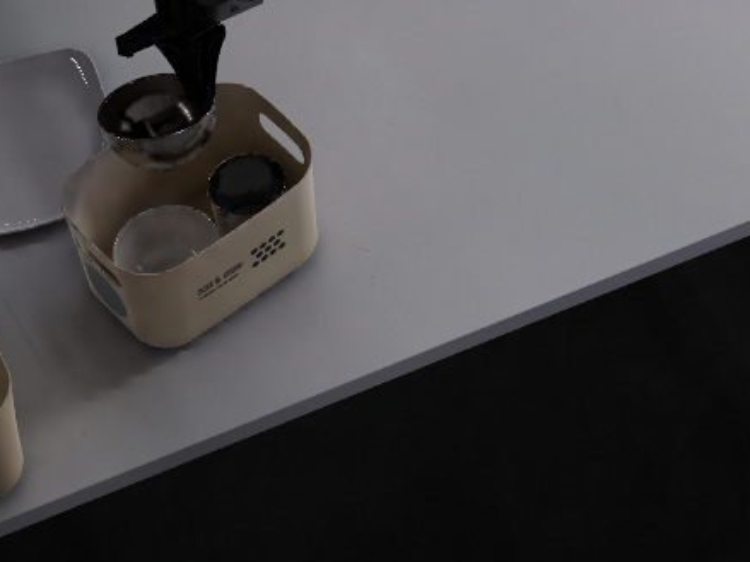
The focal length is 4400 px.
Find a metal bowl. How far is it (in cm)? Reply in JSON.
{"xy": [163, 113], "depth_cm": 450.1}
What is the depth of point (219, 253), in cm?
445.8
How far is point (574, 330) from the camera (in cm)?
542.2
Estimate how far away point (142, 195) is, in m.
4.607
